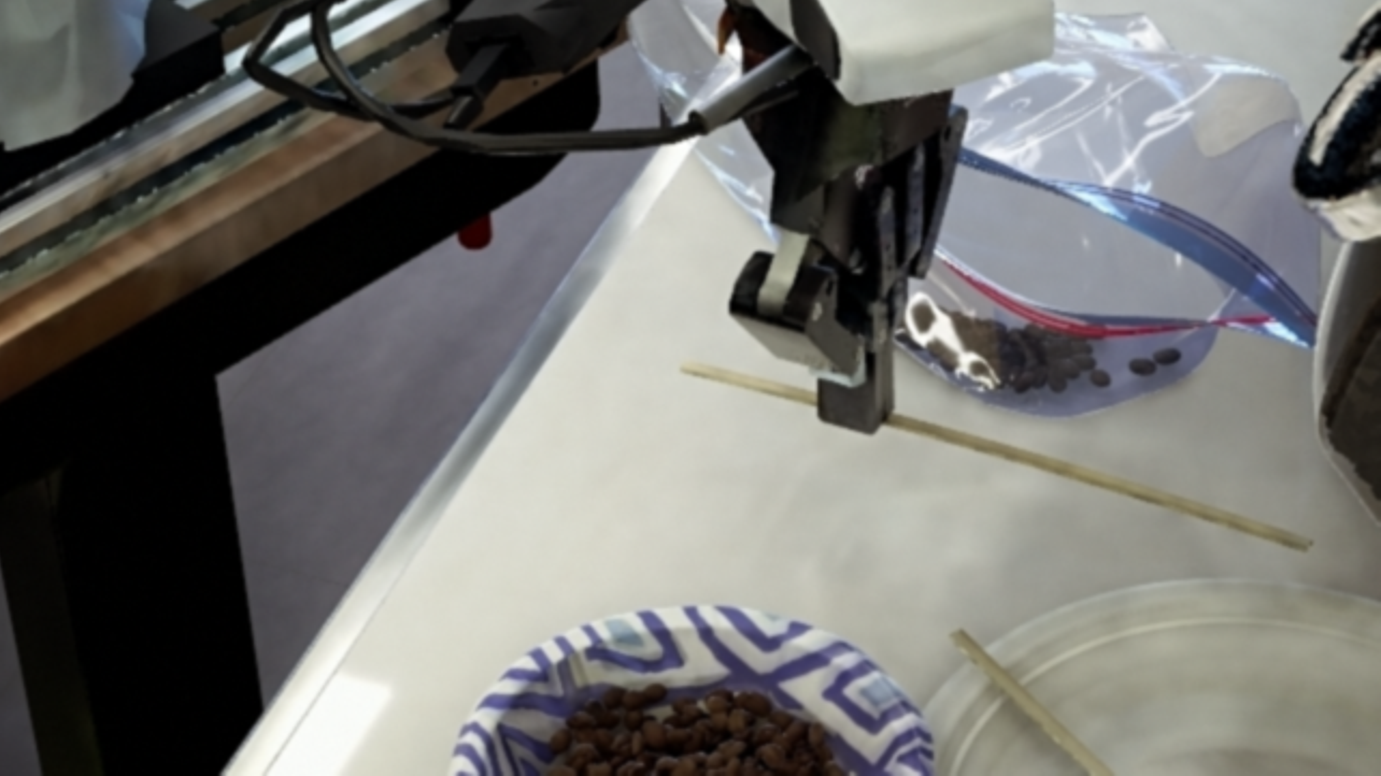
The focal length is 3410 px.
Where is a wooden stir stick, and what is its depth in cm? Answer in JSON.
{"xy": [981, 443], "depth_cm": 112.4}
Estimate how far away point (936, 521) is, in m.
1.200
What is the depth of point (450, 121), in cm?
100.3
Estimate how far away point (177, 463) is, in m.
1.617
